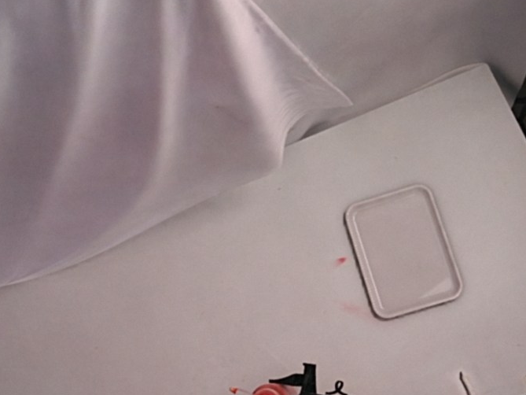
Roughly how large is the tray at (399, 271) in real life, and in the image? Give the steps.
Actual size ~ 25.9 cm
Edges: (386, 193), (421, 308)
Apparent size = sqrt((421 - 386)**2 + (308 - 193)**2) = 120 px
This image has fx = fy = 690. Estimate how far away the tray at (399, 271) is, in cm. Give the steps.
Depth = focal length * actual size / apparent size = 690 * 25.9 / 120 = 148.9 cm
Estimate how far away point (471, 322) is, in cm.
143.9
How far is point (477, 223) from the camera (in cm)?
147.6
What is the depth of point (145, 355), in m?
1.529
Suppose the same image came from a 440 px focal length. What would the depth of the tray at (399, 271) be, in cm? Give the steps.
Depth = focal length * actual size / apparent size = 440 * 25.9 / 120 = 95.0 cm
